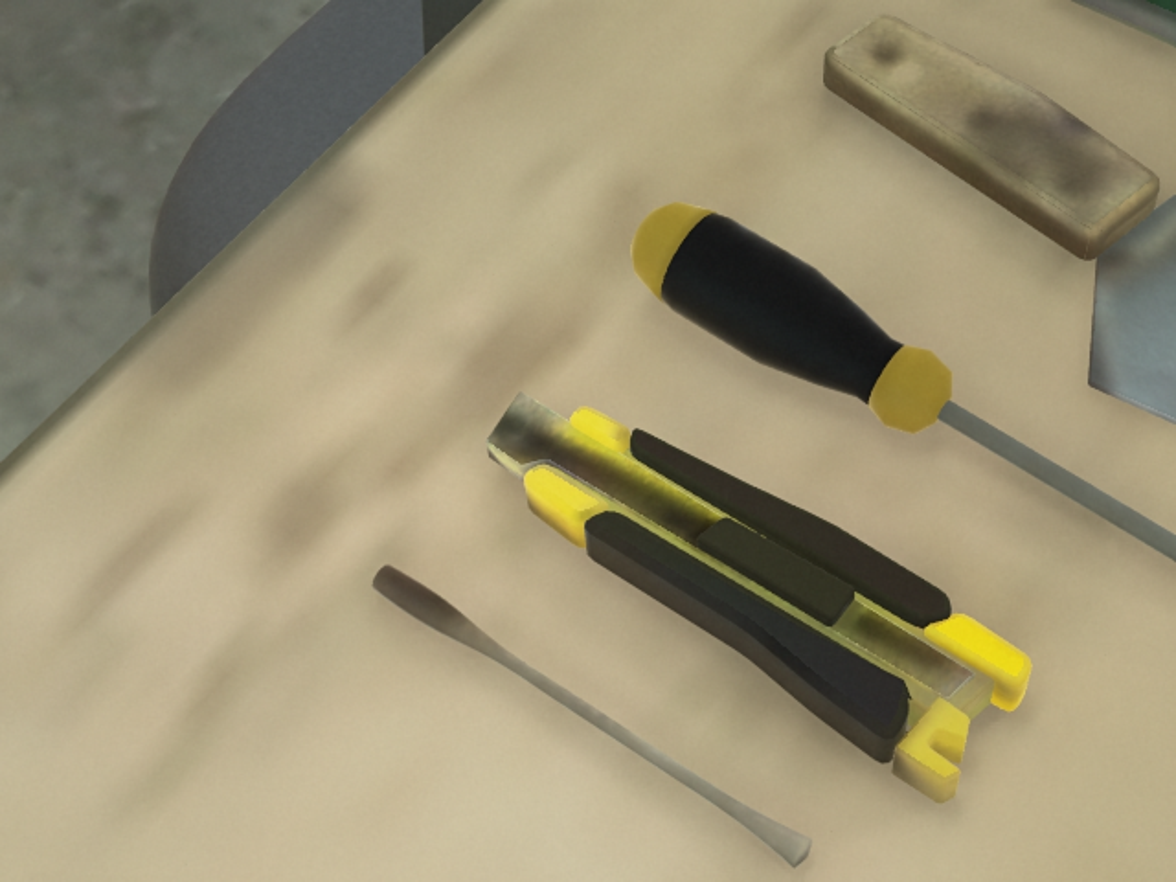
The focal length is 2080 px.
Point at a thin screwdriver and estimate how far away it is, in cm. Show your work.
Location: (440, 614)
Edge pixels: (376, 573), (806, 856)
Size in the image = √((806 − 376)² + (856 − 573)²) = 515 px
Actual size ≈ 12.2 cm
Distance = focal length × actual size ÷ size in the image = 2080 × 12.2 ÷ 515 = 49.3 cm
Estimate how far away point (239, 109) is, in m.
1.471
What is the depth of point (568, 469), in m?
0.505
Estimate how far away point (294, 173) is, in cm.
142.1
